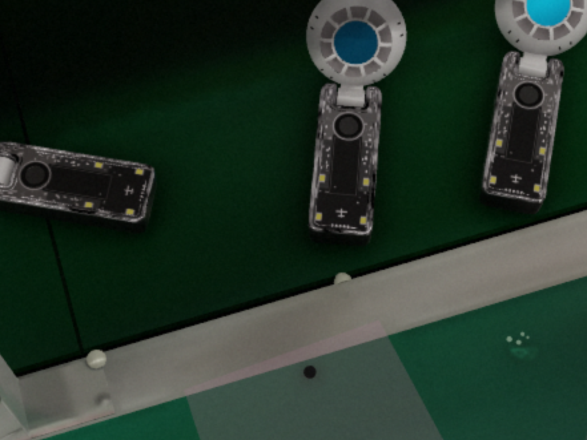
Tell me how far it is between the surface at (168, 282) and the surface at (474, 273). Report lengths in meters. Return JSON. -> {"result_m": 0.198}
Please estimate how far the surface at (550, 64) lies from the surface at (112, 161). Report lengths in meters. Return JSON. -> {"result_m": 0.298}
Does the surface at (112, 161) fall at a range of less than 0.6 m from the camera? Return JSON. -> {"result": false}
